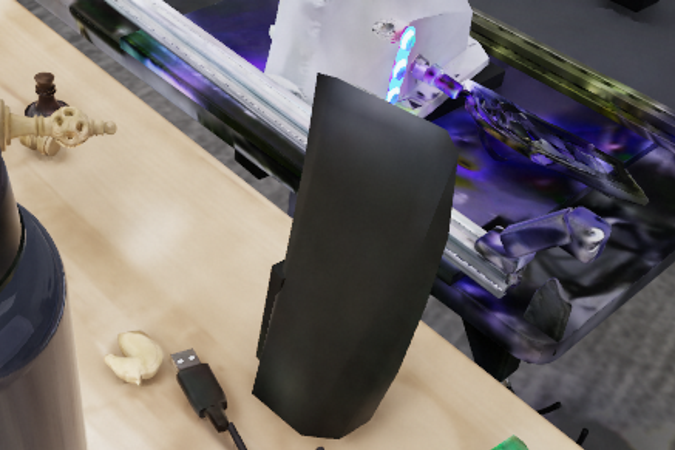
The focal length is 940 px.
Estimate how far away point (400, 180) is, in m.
0.356
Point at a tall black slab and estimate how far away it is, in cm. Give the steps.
Location: (322, 350)
Edge pixels: (287, 248), (432, 282)
Size in pixels = √((432 − 287)² + (282 − 248)²) = 149 px
Actual size ≈ 6.4 cm
Distance = focal length × actual size ÷ size in pixels = 940 × 6.4 ÷ 149 = 40.4 cm
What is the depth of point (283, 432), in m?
0.442
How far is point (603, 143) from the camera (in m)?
0.857
